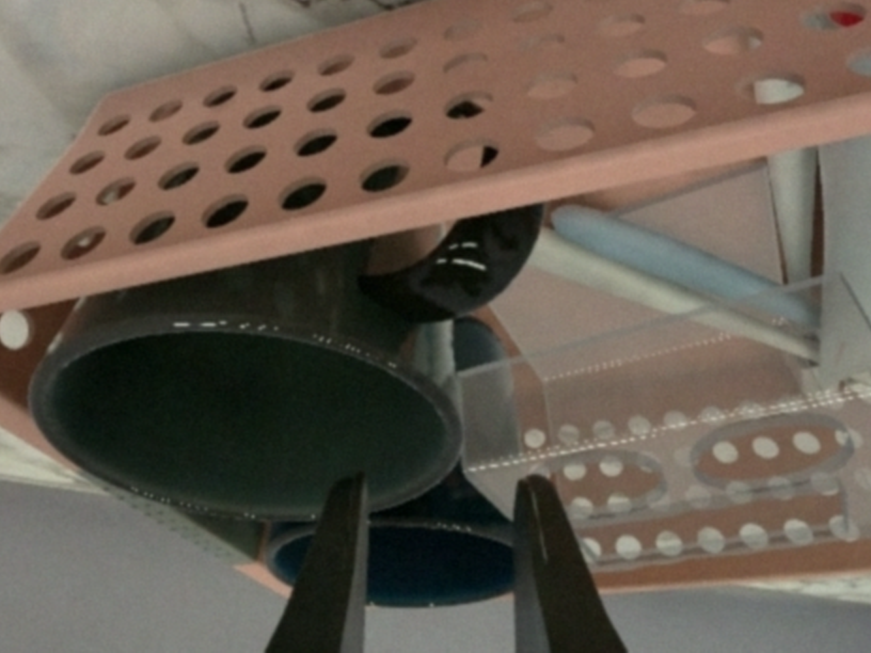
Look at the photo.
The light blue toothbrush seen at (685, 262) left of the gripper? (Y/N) N
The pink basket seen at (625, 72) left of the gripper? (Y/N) N
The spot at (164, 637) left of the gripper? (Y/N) Y
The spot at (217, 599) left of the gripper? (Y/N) Y
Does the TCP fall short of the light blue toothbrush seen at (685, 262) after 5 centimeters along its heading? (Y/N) Y
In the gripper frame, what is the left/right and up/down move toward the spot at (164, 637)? The sideways and vertical offset from the gripper's axis to the spot at (164, 637) is 16 centimeters left and 27 centimeters down.
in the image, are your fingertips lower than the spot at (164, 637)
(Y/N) N.
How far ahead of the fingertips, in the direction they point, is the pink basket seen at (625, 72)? The along-axis distance from the fingertips to the pink basket seen at (625, 72) works out to 9 centimeters.
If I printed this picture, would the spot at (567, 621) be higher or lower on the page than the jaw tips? In the picture, the spot at (567, 621) appears lower than the jaw tips.
